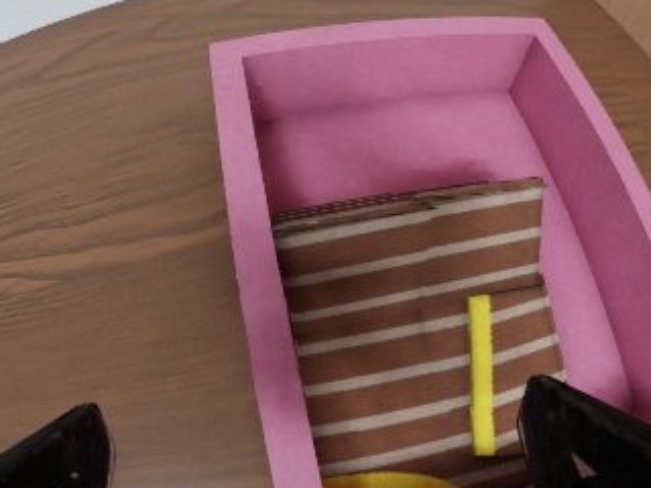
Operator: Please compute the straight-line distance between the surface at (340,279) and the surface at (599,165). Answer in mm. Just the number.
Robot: 209
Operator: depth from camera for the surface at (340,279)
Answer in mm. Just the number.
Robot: 267
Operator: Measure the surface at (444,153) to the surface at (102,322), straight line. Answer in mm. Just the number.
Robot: 296
